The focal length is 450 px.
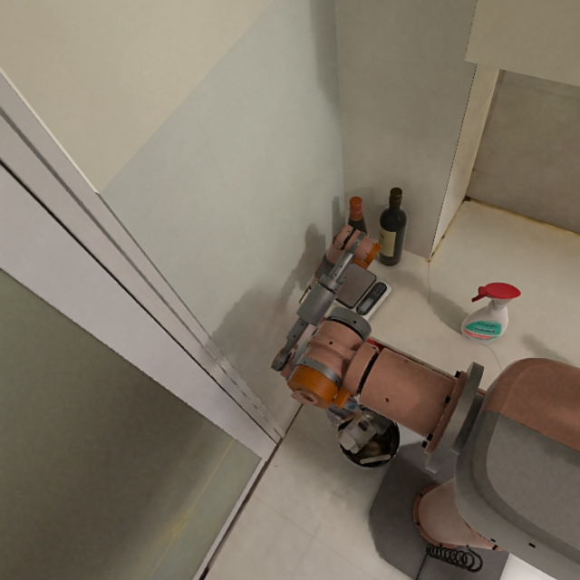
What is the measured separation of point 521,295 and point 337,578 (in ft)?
3.923

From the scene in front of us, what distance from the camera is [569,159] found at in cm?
112.1

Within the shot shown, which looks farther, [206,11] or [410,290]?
[410,290]

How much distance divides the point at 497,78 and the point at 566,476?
901 mm

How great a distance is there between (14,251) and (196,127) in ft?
0.953

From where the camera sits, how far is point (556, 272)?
49.58 inches

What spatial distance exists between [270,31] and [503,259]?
93.9 centimetres

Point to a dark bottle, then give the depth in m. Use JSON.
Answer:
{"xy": [393, 241], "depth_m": 1.217}

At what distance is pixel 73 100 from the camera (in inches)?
17.99

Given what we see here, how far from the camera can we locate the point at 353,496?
1.752 meters

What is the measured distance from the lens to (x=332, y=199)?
4.010 ft

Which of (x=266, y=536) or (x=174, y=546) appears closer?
(x=174, y=546)

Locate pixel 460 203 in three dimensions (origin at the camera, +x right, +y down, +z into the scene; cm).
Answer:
(53.0, -26.8, 139.9)

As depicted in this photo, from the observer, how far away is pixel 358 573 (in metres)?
1.633

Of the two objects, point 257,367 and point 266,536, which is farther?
point 266,536

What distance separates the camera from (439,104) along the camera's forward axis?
0.882 m

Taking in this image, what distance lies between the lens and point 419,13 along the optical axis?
758mm

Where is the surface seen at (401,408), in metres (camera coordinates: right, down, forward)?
(0.156, 0.166, 0.632)

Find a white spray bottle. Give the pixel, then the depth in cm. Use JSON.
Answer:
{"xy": [475, 328], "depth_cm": 113.9}
